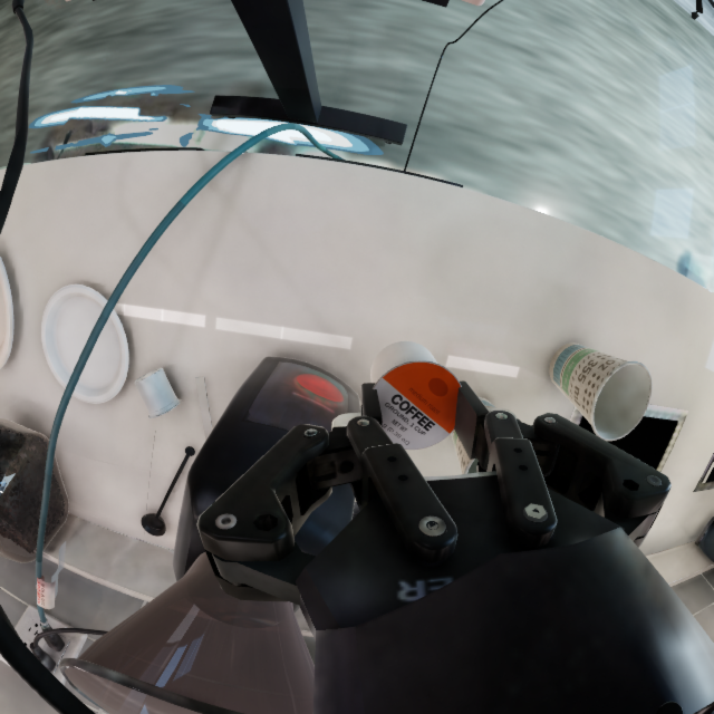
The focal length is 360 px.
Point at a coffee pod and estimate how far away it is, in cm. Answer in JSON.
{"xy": [412, 421], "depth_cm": 16.3}
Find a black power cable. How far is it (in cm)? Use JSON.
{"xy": [81, 629], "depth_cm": 24.3}
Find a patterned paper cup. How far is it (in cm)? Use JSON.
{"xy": [604, 391], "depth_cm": 36.2}
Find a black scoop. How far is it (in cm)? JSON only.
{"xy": [152, 527], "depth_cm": 46.3}
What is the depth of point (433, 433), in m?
0.166
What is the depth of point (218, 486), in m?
0.192
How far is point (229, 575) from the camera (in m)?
0.075
